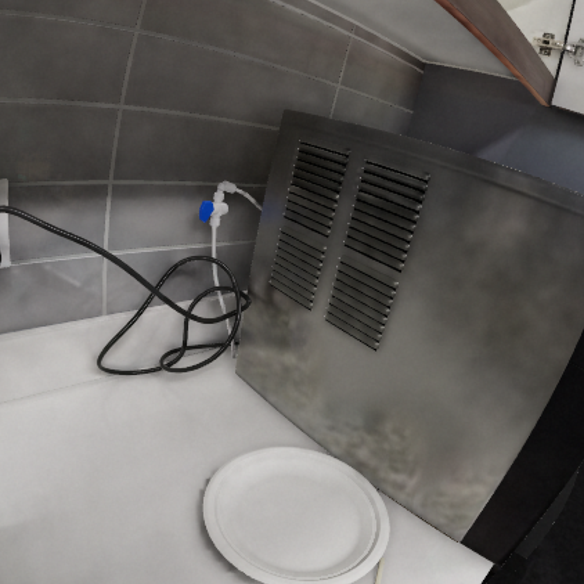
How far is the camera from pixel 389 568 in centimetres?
41.9

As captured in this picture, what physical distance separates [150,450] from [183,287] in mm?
278

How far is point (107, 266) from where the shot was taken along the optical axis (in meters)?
0.587

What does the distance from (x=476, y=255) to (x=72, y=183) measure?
0.499 metres

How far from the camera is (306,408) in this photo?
2.017 feet

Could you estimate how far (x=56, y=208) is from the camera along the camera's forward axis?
497 mm

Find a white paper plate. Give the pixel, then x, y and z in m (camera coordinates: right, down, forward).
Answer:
[309,532], at (0.012, 0.290, 0.458)

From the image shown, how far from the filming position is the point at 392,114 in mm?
867

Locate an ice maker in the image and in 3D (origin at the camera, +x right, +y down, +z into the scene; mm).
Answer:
(444,357), at (166, 74, 440)

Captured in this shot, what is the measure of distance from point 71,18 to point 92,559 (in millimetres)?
607

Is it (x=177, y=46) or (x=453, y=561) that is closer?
(x=453, y=561)

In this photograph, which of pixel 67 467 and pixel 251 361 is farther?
pixel 251 361

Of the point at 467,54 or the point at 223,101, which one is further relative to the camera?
the point at 467,54

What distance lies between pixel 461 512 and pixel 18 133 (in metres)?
0.710

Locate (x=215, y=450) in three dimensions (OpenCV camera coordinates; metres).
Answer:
(-0.112, 0.220, 0.562)

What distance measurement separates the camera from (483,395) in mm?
411

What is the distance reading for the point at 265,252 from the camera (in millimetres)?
632

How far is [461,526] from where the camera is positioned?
0.449 m

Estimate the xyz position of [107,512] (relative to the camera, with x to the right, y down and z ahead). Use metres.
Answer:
(-0.225, 0.257, 0.425)
